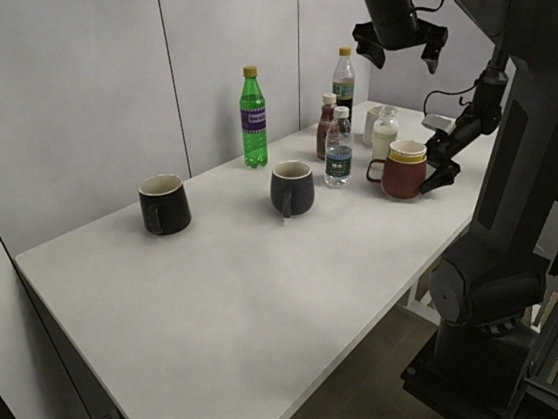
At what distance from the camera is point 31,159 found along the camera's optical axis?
2.290 ft

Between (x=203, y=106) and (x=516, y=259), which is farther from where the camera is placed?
(x=203, y=106)

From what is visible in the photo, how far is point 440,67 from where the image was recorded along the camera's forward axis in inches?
49.07

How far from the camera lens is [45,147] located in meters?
0.709

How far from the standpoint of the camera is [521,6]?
0.850 feet

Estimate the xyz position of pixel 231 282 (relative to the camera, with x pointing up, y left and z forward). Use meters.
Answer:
(-0.119, 0.078, 0.649)

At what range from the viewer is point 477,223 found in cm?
37.0

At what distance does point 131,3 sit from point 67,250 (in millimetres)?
473

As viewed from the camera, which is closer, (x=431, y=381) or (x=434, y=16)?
(x=431, y=381)

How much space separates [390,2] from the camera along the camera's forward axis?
1.711 feet

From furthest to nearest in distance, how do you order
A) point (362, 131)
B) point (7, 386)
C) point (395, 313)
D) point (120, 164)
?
point (395, 313), point (362, 131), point (120, 164), point (7, 386)

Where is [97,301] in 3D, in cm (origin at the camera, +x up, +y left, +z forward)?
(-14.4, 28.5, 62.1)

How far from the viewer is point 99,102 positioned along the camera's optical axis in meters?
0.754

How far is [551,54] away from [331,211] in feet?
1.871

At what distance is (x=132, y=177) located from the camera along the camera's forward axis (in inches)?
33.77

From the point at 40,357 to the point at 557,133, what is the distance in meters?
0.764

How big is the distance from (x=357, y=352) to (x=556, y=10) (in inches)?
52.36

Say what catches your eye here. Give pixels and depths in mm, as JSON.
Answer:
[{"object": "dark blue mug", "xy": [295, 197], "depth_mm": 775}, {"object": "red mug", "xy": [409, 182], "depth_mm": 814}, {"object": "yellow cup", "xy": [400, 154], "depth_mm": 802}, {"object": "clear water bottle", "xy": [339, 156], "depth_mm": 857}, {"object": "green soda bottle", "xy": [255, 128], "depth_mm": 933}, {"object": "black mug", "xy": [154, 196], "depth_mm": 720}]
